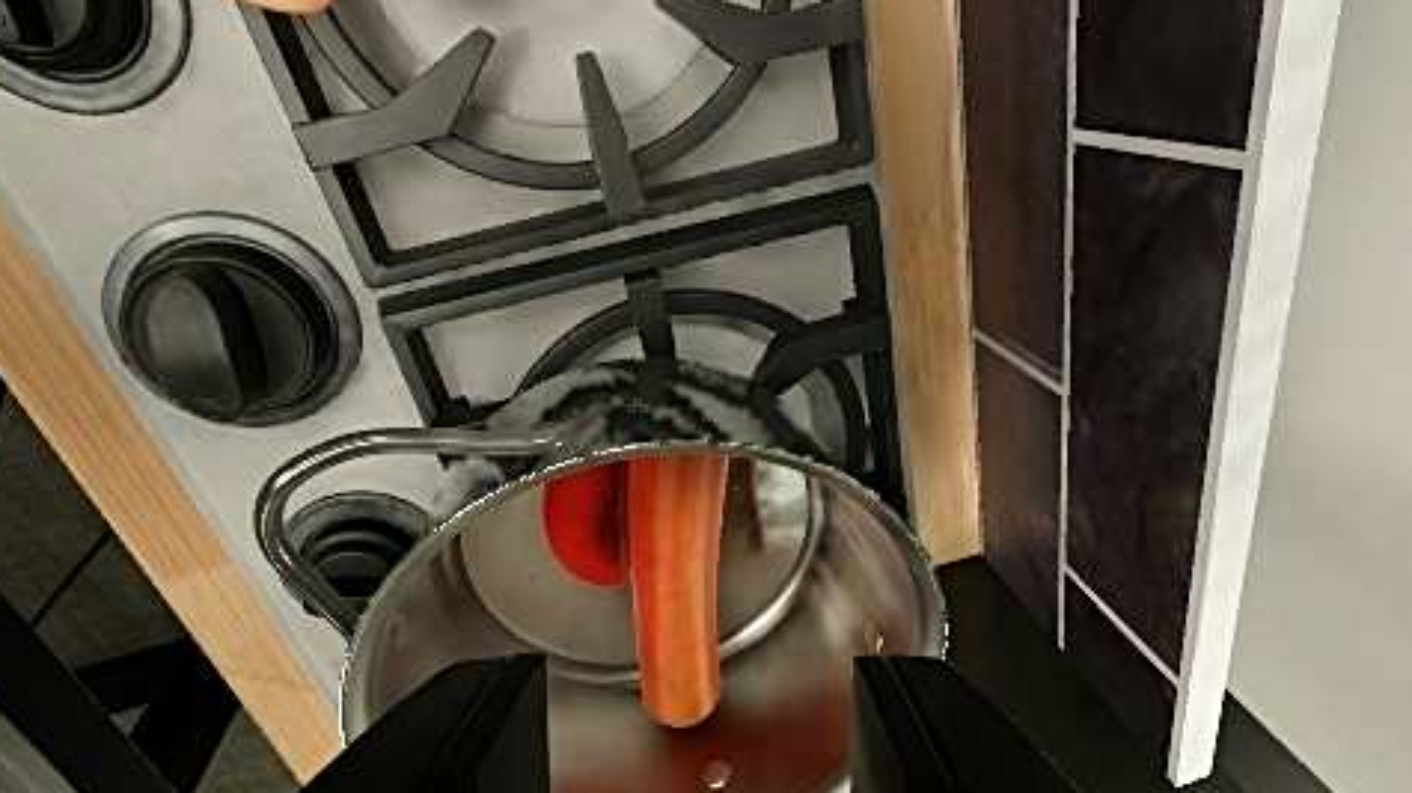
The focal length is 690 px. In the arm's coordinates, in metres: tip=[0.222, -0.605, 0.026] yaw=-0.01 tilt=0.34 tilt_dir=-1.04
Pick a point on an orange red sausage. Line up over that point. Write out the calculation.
Orange red sausage: at (691, 491)
Where the gripper would land: (650, 473)
Gap right in the picture ≈ 0.009 m
Gap up in the picture ≈ -0.005 m
Picture right, in the arm's axes = (cos(yaw), sin(yaw)) = (cos(-0.01), sin(-0.01)) = (1.000, -0.010)
Picture up, in the arm's axes = (-sin(yaw), cos(yaw)) = (0.010, 1.000)
Move = gap right · picture right + gap up · picture up = 0.009 · (1.000, -0.010) + (-0.005) · (0.010, 1.000) = (0.009, -0.005) m
Goal = tip + move = (0.222, -0.605) + (0.009, -0.005) = (0.231, -0.610) m
Length of the move = √(0.009² + (-0.005)²) = 0.010 m
Lined up already (within 0.02 m)? 0.010 < 0.02, so yes
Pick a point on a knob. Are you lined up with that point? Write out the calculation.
Knob: at (200, 301)
Where the gripper would land: (650, 473)
Gap right in the picture ≈ -0.097 m
Gap up in the picture ≈ 0.042 m
Picture right, in the arm's axes = (cos(yaw), sin(yaw)) = (cos(-0.01), sin(-0.01)) = (1.000, -0.010)
Picture up, in the arm's axes = (-sin(yaw), cos(yaw)) = (0.010, 1.000)
Move = gap right · picture right + gap up · picture up = -0.097 · (1.000, -0.010) + 0.042 · (0.010, 1.000) = (-0.097, 0.043) m
Goal = tip + move = (0.222, -0.605) + (-0.097, 0.043) = (0.125, -0.562) m
Length of the move = √((-0.097)² + 0.043²) = 0.106 m
Lined up (within 0.02 m)? 0.106 ≥ 0.02, so no
